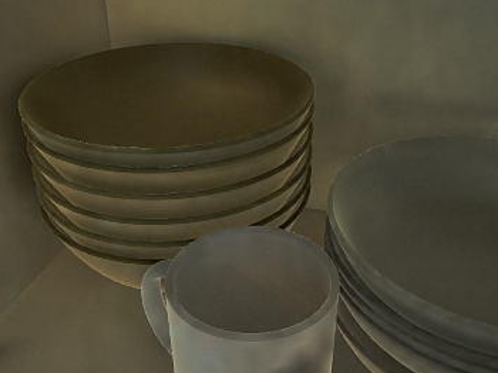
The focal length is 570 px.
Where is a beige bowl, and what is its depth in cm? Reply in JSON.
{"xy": [94, 110], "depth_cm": 42.4}
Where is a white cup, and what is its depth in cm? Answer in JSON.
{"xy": [258, 369], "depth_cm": 24.8}
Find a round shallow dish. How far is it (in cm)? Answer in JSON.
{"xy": [480, 224], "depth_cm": 38.4}
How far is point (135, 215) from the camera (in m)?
0.322
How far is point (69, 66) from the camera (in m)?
0.415
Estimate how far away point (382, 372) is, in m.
0.291
